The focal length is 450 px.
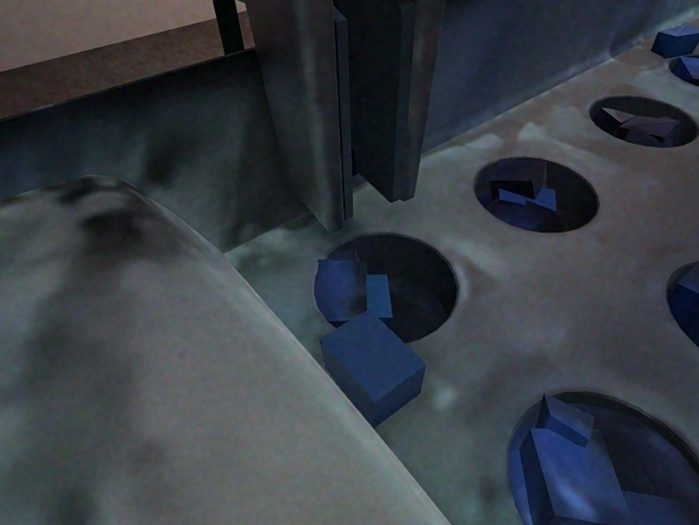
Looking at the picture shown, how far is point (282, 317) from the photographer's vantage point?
0.324ft

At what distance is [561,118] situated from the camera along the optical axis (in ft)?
0.502

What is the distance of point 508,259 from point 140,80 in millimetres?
88

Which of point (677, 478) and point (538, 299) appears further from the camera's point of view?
point (538, 299)

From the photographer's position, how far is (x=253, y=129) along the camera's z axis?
100mm

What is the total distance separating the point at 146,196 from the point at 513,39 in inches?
4.67

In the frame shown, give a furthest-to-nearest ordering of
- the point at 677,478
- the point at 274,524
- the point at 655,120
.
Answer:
the point at 655,120, the point at 677,478, the point at 274,524

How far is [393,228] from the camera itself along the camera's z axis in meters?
0.117

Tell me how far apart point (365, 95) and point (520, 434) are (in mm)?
75

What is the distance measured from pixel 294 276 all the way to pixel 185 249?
36mm

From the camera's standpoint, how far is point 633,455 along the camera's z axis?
0.263ft

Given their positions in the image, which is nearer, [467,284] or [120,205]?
[120,205]

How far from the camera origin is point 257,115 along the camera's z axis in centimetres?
9.9

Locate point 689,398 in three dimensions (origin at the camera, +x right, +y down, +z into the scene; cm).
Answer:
(6.4, 2.6, 8.3)

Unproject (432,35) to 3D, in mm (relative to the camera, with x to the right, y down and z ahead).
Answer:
(15, -41, 80)

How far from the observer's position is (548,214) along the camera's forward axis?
0.392 ft

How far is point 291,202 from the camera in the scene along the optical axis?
12.0cm
